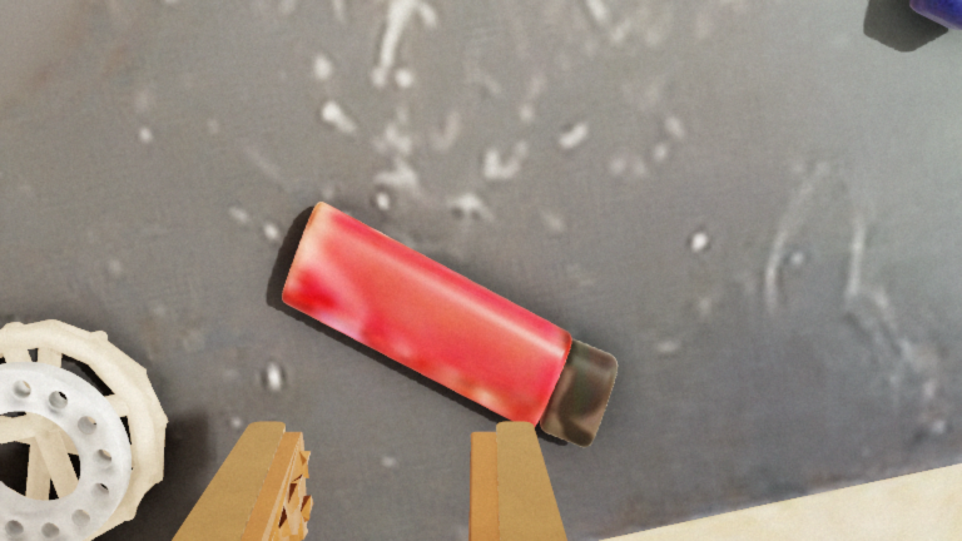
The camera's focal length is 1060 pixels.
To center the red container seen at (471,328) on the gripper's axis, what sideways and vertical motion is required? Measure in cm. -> right: 0.8 cm and down: 2.1 cm
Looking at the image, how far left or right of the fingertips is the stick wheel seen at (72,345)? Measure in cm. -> left: 8.1 cm
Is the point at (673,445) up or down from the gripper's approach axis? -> down
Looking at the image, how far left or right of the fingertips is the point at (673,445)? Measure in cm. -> right: 5.6 cm
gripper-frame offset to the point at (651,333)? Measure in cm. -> right: 5.0 cm, down: 2.6 cm and forward: 11.7 cm
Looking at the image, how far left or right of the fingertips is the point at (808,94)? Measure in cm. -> right: 8.2 cm
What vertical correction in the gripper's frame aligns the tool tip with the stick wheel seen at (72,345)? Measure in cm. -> down: 2.6 cm
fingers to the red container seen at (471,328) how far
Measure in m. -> 0.108 m
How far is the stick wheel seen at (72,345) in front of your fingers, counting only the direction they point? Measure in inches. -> 4.3 in
